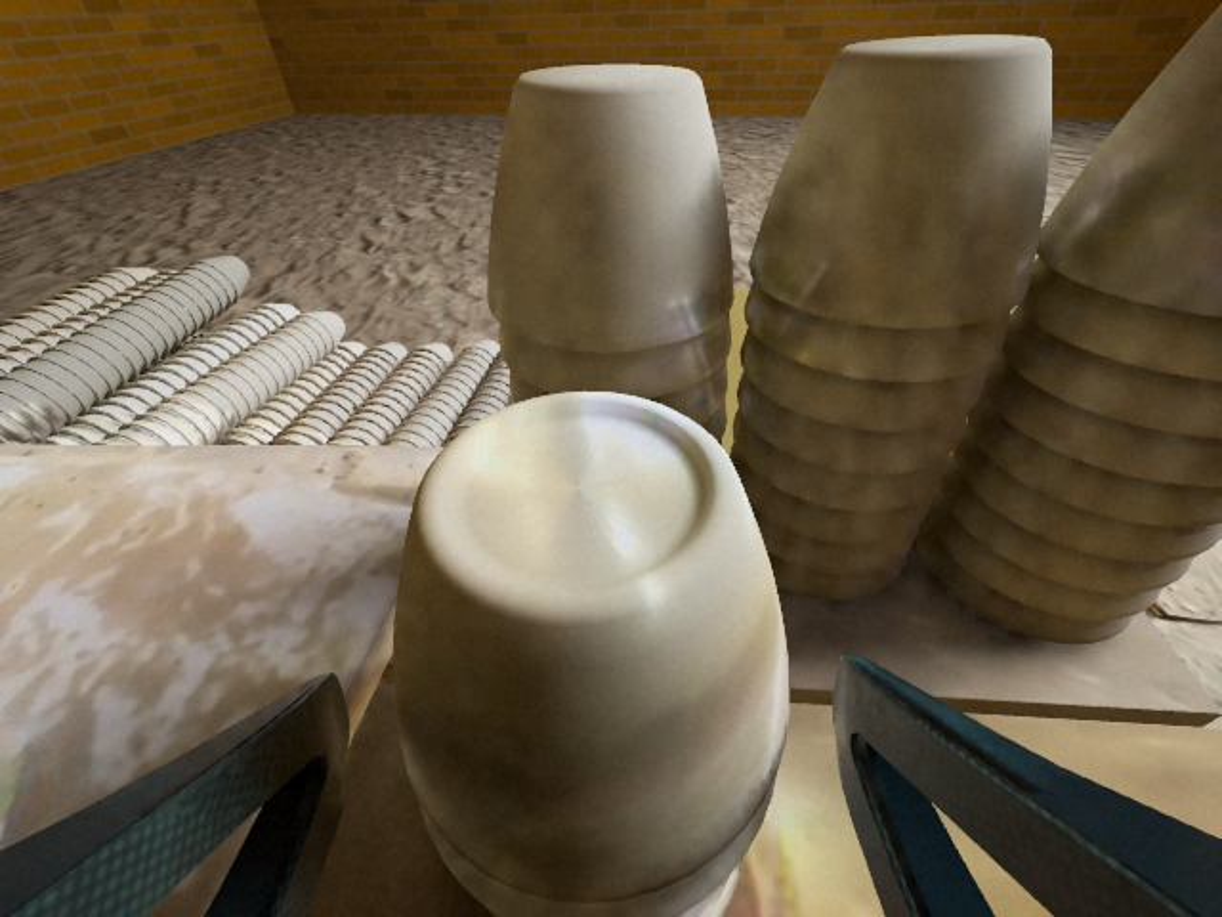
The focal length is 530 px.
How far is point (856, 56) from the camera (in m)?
0.112
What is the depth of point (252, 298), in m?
1.566
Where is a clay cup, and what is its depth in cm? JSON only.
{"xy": [533, 648], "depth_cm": 5.3}
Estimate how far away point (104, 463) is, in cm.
23.5
